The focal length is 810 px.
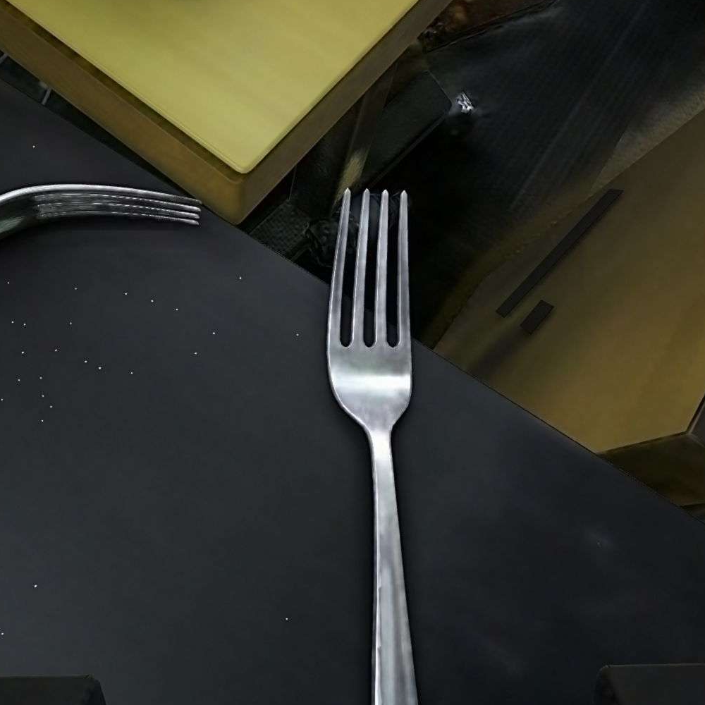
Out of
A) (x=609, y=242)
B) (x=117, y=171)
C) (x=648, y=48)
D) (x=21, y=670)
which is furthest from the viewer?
(x=648, y=48)

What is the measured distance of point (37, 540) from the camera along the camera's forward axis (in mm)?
205

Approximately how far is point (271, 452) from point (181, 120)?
9.6cm

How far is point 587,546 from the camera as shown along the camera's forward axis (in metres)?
0.229

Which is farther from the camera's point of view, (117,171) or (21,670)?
(117,171)

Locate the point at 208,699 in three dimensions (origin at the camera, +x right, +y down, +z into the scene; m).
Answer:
(-0.035, 0.085, 0.199)

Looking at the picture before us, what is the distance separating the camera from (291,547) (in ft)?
0.707

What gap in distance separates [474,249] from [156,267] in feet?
2.998

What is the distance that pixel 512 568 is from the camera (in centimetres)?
22.3

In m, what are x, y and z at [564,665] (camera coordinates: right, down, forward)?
(0.057, 0.084, 0.216)

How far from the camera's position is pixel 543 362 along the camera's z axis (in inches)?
22.86

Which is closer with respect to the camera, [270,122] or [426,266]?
[270,122]

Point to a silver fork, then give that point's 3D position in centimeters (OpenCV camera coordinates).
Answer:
(372,377), at (0.6, 0.7, 23.4)

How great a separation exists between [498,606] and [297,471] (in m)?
0.066

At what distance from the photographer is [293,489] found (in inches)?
8.70

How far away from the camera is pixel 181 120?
0.745 ft

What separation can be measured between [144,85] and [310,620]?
0.154 m

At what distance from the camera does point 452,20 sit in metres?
1.179
